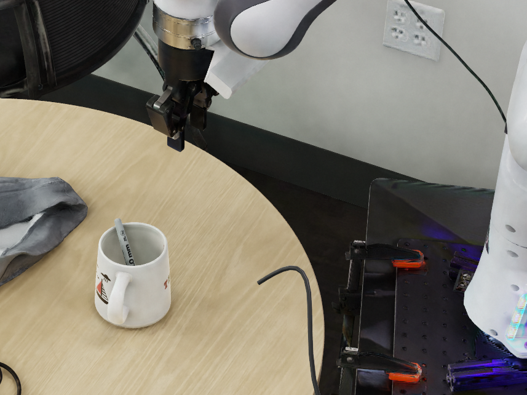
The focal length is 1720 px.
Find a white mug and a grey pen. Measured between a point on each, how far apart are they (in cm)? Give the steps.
White mug: pixel (115, 303), depth ≈ 213.6 cm
Grey pen: pixel (126, 258), depth ≈ 220.8 cm
Gap across the image ≈ 5.3 cm
Depth gap = 220.8 − 213.6 = 7.2 cm
Distance = √(gap across the image² + depth gap²) = √(5.3² + 7.2²) = 8.9 cm
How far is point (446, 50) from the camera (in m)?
3.301
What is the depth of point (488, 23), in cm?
322.3
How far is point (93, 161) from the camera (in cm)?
248.1
